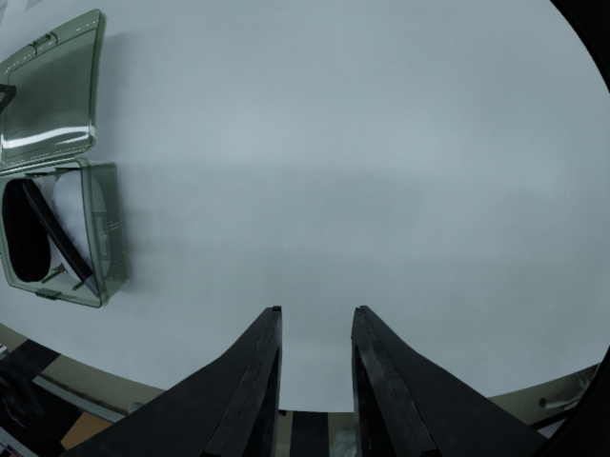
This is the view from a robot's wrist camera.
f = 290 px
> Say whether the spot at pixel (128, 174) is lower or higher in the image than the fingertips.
The spot at pixel (128, 174) is higher in the image.
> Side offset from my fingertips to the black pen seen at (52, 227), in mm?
210 millimeters to the left or so.
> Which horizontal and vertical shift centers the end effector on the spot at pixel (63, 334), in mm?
Slide 311 millimeters to the left and 160 millimeters down.
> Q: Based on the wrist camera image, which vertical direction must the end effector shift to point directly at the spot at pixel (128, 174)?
Looks like up.
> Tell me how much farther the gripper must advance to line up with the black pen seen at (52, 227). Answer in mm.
Close to 73 millimeters.
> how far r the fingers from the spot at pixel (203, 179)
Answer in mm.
Close to 153 millimeters.
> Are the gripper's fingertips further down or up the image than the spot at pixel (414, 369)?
In the image, the gripper's fingertips appear further up.
